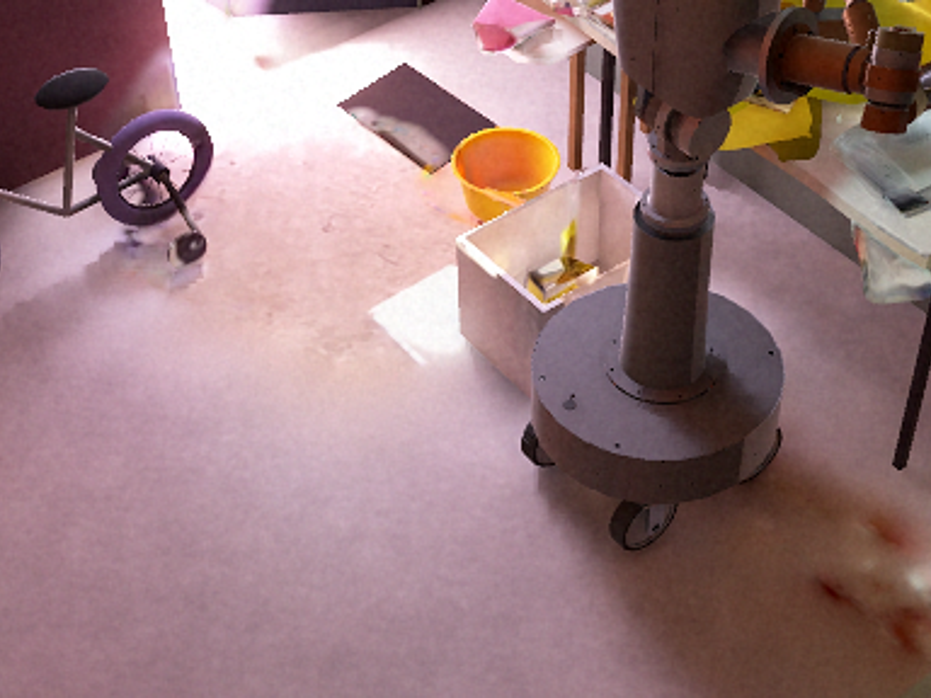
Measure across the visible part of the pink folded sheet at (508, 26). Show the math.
True size ≈ 19.2 cm
Opposite edges: (472, 26), (552, 26)
Apparent size = 552 - 472 = 80 px
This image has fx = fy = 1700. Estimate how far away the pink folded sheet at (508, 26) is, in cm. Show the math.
Depth = focal length · true size / apparent size = 1700 · 19.2 / 80 = 408.0 cm
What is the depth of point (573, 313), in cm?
380.8
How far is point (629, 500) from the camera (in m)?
3.598
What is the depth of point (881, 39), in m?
2.742
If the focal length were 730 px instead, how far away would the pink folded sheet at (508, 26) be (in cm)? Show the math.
Depth = focal length · true size / apparent size = 730 · 19.2 / 80 = 175.2 cm
